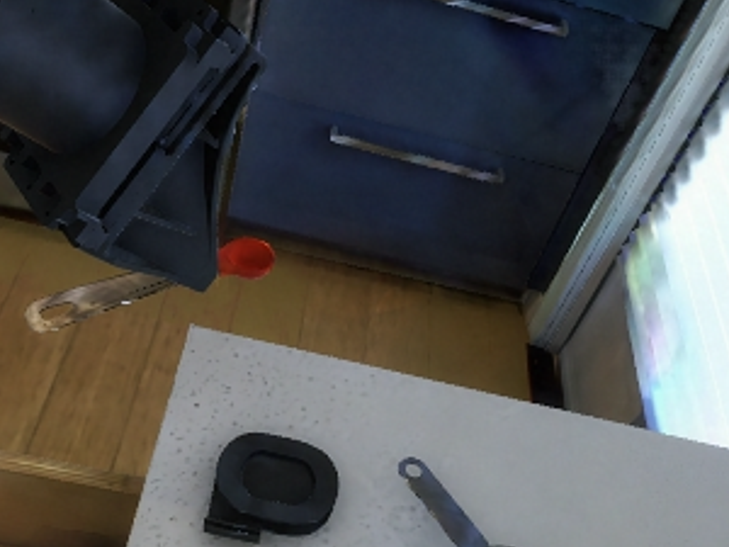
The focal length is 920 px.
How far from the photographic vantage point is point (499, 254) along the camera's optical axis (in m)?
1.93

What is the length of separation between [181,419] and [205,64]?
22.6cm

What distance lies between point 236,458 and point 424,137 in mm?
1346

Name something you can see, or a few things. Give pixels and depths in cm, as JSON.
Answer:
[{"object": "measuring spoon", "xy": [100, 297], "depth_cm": 40.8}]

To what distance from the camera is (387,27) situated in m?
1.61

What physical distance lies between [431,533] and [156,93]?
0.27m

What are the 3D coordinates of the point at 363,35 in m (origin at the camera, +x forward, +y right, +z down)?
(1.625, -0.001, -0.402)

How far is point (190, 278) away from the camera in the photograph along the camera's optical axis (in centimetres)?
41.6

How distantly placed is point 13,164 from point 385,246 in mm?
1569

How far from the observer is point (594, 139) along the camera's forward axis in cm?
174.3

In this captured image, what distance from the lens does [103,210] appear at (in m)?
0.35

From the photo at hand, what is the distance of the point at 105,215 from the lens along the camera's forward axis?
1.142ft

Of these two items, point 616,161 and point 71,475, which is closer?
point 71,475

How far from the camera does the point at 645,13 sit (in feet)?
5.16

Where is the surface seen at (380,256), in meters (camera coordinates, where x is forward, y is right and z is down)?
(2.041, 0.035, -0.034)

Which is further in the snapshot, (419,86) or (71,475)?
(419,86)

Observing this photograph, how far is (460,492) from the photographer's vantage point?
0.51m
